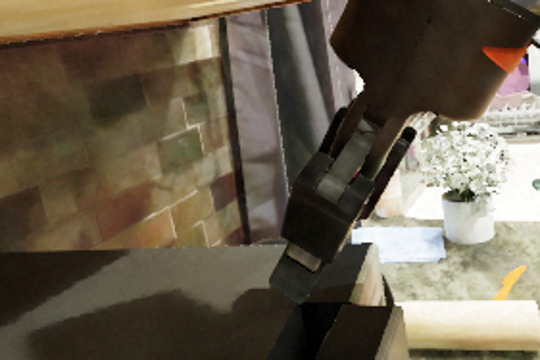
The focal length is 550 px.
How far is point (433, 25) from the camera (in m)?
0.20
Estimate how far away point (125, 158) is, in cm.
73.7
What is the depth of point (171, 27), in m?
0.82
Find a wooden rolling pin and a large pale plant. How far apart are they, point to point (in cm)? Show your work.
Wooden rolling pin: pixel (458, 330), depth ≈ 73.9 cm
Large pale plant: pixel (460, 214), depth ≈ 107.7 cm
Difference across the image ≈ 16.0 cm
Depth difference = 107.7 − 73.9 = 33.8 cm
Total distance = √(difference across the image² + depth difference²) = √(16.0² + 33.8²) = 37.4 cm
